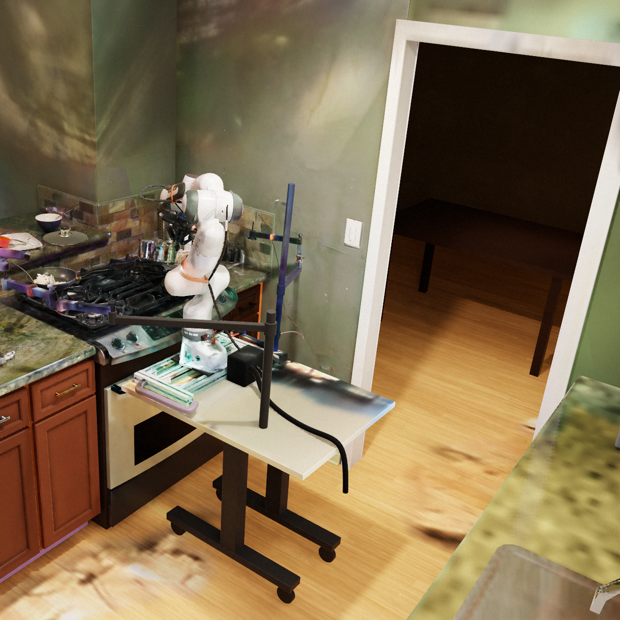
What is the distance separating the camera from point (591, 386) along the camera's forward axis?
9.005 feet

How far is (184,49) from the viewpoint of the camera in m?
3.455

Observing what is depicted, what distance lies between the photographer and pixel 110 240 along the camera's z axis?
3467 millimetres

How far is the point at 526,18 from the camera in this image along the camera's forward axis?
101.18 inches

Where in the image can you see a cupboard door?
(78,478)

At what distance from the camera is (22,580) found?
281.9 cm

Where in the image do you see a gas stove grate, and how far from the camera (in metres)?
(146,287), 3.178 metres

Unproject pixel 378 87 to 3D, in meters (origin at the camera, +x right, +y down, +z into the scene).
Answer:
(0.279, -0.911, 2.963)

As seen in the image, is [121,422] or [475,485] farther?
[475,485]

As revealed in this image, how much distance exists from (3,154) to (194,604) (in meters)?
2.373

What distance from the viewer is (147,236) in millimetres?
3664

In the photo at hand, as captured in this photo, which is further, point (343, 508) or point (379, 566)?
point (343, 508)

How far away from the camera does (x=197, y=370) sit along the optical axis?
110.31 inches

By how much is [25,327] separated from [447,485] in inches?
83.80

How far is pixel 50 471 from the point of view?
272.4cm

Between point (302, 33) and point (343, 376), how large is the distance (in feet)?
5.172

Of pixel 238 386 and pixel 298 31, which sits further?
pixel 298 31

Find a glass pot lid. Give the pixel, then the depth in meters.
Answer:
(56, 240), 3.151 meters

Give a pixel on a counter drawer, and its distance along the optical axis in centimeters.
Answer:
[59, 384], 263.5 centimeters

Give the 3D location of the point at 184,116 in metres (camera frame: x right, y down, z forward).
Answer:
(-0.623, -0.957, 3.581)

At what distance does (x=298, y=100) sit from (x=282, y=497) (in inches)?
68.20
